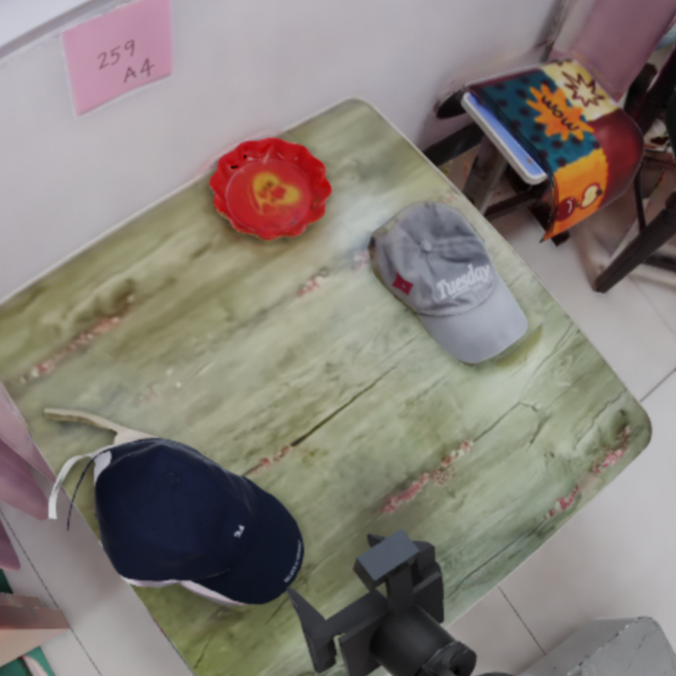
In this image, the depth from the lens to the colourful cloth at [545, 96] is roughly 139.0 cm.
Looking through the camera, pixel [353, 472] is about 97.4 cm away.
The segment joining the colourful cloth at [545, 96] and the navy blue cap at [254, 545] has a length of 110.3 cm.
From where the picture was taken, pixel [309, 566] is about 91.5 cm away.
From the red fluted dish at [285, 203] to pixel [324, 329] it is 23.1 cm.
